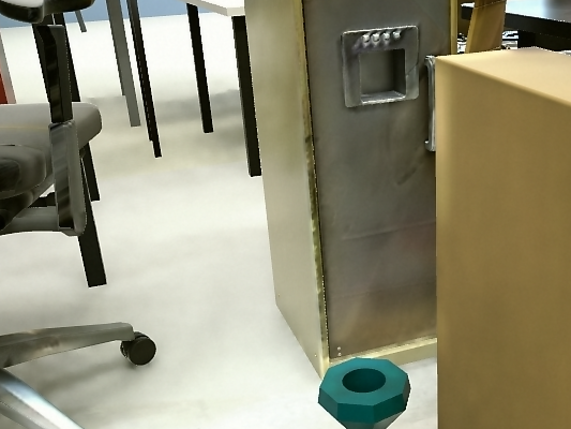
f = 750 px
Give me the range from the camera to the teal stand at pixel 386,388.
about 105 cm
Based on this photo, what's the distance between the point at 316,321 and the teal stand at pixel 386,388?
about 38 cm
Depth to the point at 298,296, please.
about 154 cm
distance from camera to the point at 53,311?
about 187 cm
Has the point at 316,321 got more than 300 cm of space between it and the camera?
no
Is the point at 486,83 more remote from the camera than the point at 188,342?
no
